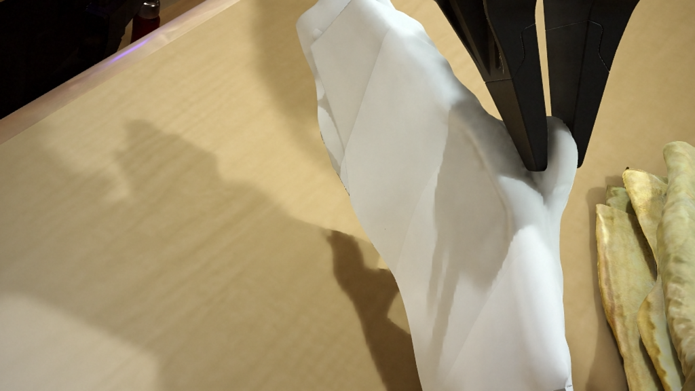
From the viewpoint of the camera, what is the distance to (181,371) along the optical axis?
451 mm

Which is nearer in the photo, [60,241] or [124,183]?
[60,241]

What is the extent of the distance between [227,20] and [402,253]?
281mm

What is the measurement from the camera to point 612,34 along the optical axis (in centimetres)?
35.5

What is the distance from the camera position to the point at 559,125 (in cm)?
36.4

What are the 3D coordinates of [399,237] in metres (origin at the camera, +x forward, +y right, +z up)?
(0.425, 0.021, -0.017)

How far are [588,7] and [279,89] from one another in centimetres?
28.5

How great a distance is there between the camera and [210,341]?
46.7 cm

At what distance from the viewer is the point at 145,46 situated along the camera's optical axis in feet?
2.020

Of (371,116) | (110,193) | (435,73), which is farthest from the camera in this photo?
(110,193)

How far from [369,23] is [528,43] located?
0.379 feet

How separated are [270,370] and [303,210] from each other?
0.347 feet

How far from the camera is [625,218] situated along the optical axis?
1.898ft

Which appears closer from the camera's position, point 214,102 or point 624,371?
point 624,371

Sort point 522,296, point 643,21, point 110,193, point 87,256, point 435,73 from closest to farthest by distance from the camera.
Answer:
point 522,296, point 435,73, point 87,256, point 110,193, point 643,21

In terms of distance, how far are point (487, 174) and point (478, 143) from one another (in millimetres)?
14

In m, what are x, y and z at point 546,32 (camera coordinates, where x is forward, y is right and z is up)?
(0.387, 0.074, 0.060)

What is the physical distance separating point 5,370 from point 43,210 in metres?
0.096

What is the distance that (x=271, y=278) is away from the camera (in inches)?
19.72

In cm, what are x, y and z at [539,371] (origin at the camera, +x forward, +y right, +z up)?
(29.9, 5.5, -5.0)

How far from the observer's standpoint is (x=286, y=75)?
62.1cm

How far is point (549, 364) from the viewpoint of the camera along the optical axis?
11.66 inches
